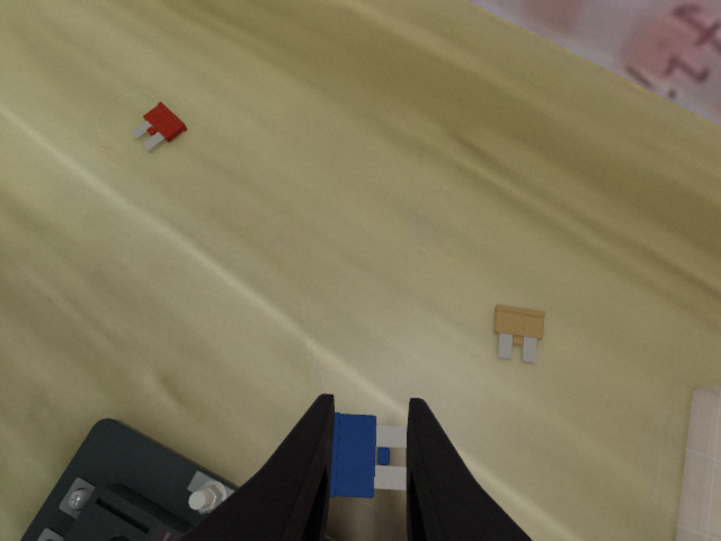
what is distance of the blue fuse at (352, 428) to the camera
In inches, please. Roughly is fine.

The blue fuse at (352, 428) has a depth from the camera of 4 inches.

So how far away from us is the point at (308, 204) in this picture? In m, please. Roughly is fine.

The range from the camera to the point at (308, 204) is 0.20 meters.

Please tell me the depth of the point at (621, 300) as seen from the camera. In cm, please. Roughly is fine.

In camera coordinates, the point at (621, 300) has a depth of 19 centimeters.

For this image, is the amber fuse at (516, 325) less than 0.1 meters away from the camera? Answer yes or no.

no

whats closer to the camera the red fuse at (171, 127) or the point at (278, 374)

Between the red fuse at (171, 127) and the point at (278, 374), the one more in the foreground is the point at (278, 374).

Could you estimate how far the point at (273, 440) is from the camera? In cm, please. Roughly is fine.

In this image, the depth of the point at (273, 440) is roughly 17 centimeters.

